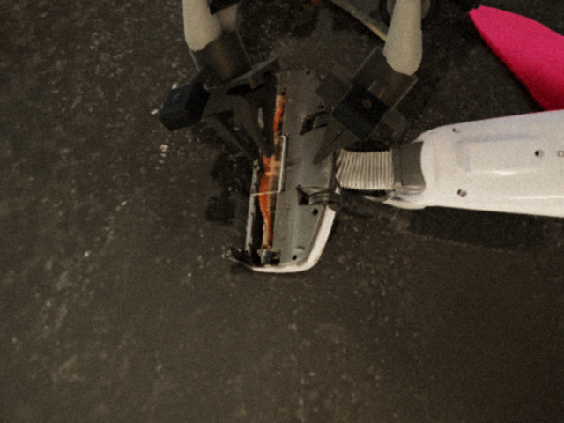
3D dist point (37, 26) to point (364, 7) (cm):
47.4
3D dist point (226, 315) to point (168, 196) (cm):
17.5
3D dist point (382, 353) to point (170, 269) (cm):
28.6
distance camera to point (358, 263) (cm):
70.5
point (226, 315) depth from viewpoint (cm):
68.6
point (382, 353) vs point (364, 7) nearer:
point (382, 353)
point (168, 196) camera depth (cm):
72.8
